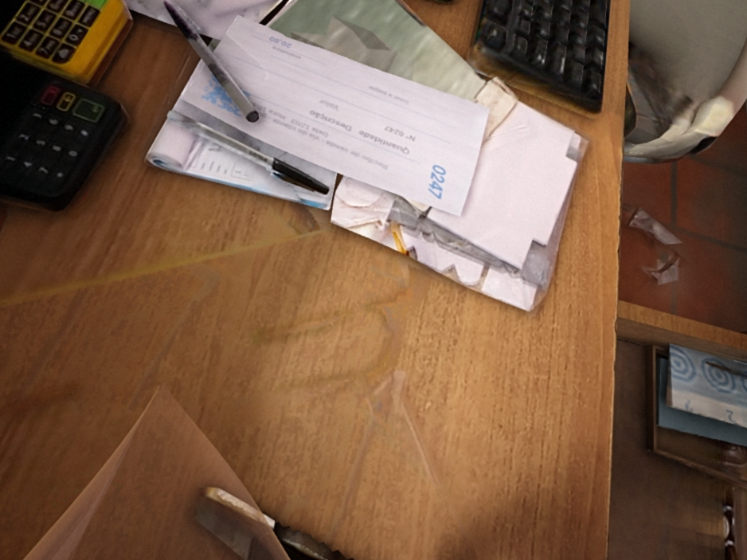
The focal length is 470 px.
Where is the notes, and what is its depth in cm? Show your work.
Position in the image: (730, 417)
Edges: (704, 436), (722, 357)
Size in pixels = sqrt((722 - 704)^2 + (436 - 357)^2) = 81 px
Actual size ≈ 7.9 cm
Depth = focal length * actual size / size in pixels = 470 * 7.9 / 81 = 45.8 cm
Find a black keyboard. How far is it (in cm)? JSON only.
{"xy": [528, 20], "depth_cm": 39.5}
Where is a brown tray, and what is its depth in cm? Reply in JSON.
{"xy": [744, 464], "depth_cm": 46.9}
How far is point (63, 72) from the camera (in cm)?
29.1
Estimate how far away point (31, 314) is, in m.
0.265
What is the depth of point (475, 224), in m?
0.338
